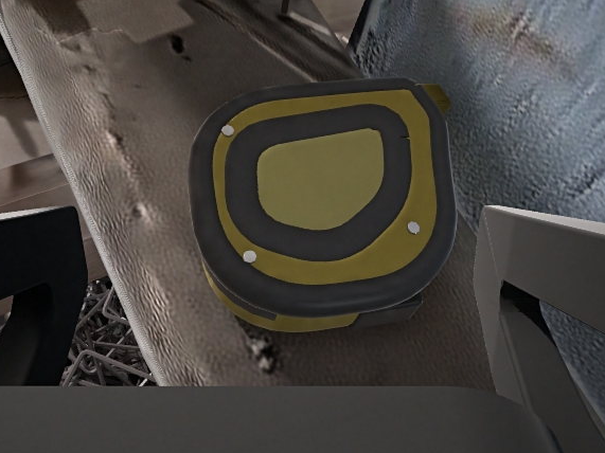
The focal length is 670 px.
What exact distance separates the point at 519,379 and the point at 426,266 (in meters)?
0.084

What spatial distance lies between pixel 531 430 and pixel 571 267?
0.049 metres

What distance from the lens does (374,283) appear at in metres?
0.168

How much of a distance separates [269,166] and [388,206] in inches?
1.32

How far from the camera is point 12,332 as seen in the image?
0.311 ft

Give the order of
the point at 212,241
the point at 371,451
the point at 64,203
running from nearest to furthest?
the point at 371,451 < the point at 212,241 < the point at 64,203

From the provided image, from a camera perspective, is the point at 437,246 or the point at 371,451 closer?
the point at 371,451

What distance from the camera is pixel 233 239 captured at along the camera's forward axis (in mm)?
168

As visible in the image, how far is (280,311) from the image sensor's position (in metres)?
0.166

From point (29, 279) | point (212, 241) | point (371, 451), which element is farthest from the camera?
point (212, 241)

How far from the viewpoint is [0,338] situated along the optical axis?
0.094m

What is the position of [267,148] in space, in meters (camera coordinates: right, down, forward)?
(-0.010, -0.021, 0.182)

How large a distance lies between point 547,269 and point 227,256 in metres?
0.099

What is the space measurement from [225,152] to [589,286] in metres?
0.125

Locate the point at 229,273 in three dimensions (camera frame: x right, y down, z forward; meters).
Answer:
(-0.018, 0.011, 0.165)

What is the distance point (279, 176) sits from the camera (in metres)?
0.178

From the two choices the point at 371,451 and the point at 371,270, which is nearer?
the point at 371,451

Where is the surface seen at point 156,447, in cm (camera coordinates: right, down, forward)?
(-0.6, 0.9, 2.6)

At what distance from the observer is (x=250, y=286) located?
0.537 ft

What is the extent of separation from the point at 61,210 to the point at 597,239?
0.073 meters

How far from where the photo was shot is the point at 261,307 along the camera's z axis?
0.167m

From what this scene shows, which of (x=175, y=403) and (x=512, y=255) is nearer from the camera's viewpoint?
(x=175, y=403)

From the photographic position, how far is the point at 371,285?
168 mm
